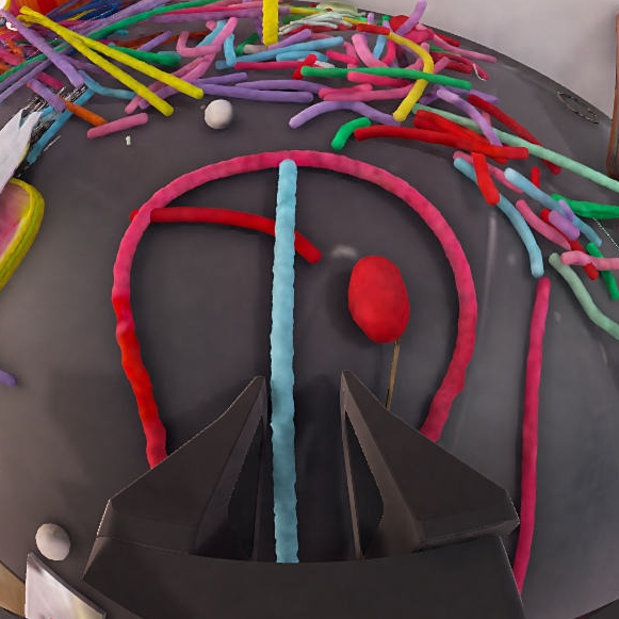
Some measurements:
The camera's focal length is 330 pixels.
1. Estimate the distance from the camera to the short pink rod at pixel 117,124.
~156 mm
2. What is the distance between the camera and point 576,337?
~131 mm
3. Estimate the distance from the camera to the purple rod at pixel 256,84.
~164 mm
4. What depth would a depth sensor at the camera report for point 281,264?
~120 mm
